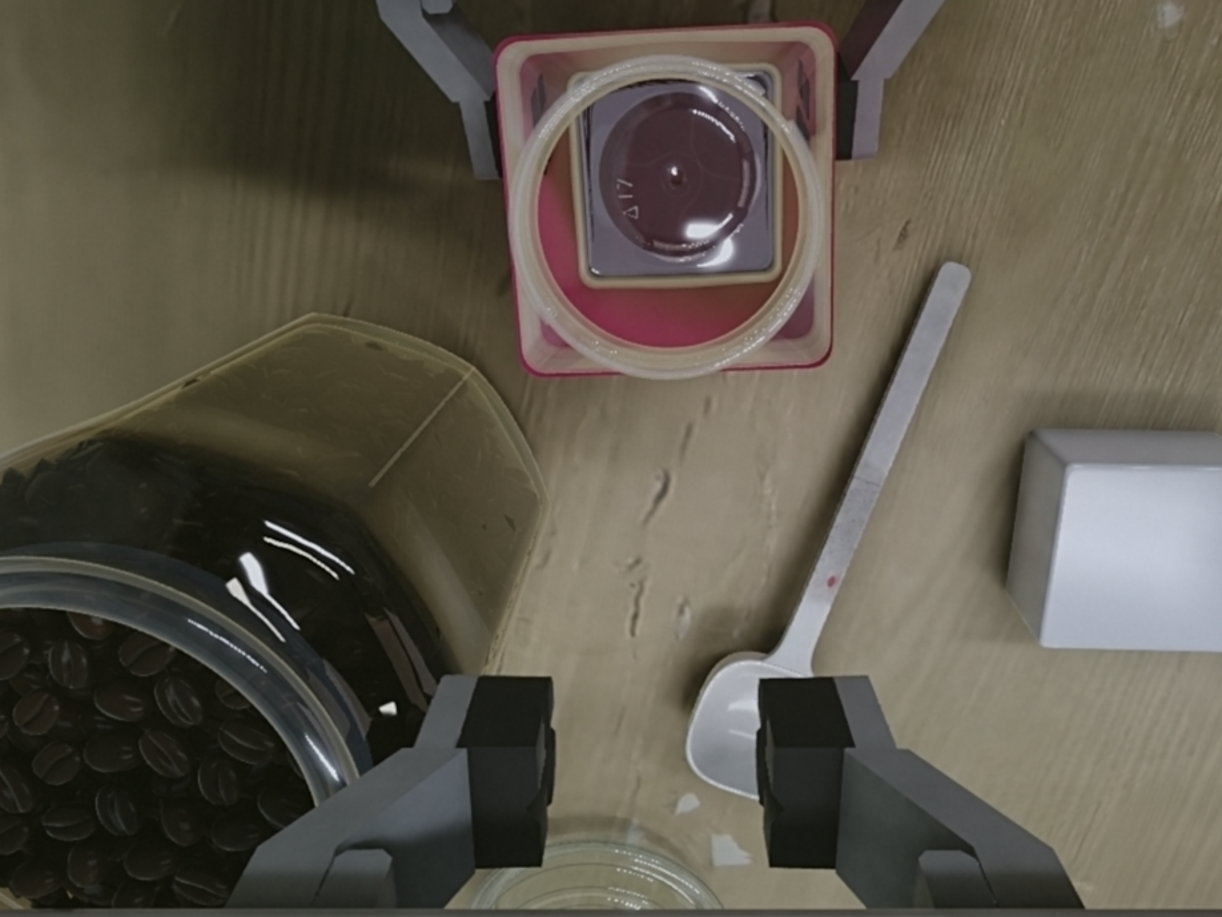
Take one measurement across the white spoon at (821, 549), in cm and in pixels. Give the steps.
True size: about 17.5 cm
Opposite edges: (711, 783), (957, 263)
Apparent size = sqrt((957 - 711)^2 + (783 - 263)^2) = 575 px
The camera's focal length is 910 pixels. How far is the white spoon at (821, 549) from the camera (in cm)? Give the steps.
Depth = focal length * true size / apparent size = 910 * 17.5 / 575 = 27.7 cm
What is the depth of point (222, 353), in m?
0.270
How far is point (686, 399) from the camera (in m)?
0.269
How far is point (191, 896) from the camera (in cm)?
16.6
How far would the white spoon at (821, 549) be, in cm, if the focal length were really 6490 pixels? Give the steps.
Depth = focal length * true size / apparent size = 6490 * 17.5 / 575 = 197.5 cm
